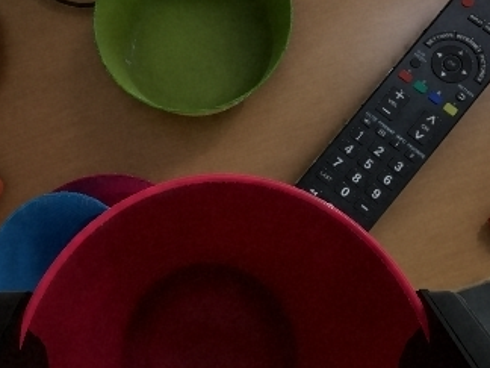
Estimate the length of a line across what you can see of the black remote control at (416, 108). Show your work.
Real size ≈ 4.9 cm
Edge pixels: (382, 80), (448, 134)
Size in the image = √((448 - 382)² + (134 - 80)²) = 85 px
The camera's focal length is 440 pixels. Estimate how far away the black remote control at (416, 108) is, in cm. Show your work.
Distance from the camera = focal length · real size / size in the image = 440 · 4.9 / 85 = 25.4 cm
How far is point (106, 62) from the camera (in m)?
0.261
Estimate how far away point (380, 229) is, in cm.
27.5
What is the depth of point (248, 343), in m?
0.145
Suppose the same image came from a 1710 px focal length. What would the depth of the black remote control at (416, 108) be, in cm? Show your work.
Distance from the camera = focal length · real size / size in the image = 1710 · 4.9 / 85 = 98.6 cm
